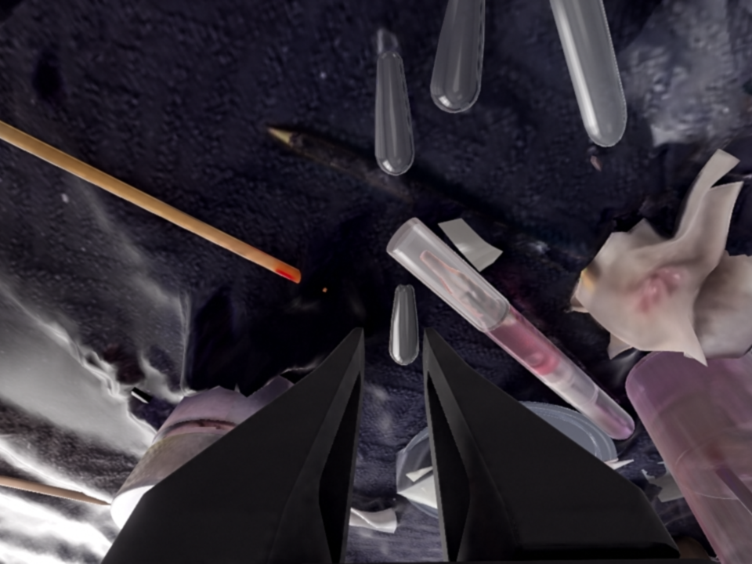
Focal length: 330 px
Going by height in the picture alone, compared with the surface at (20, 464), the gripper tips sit higher.
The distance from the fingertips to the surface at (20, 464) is 20.7 cm.
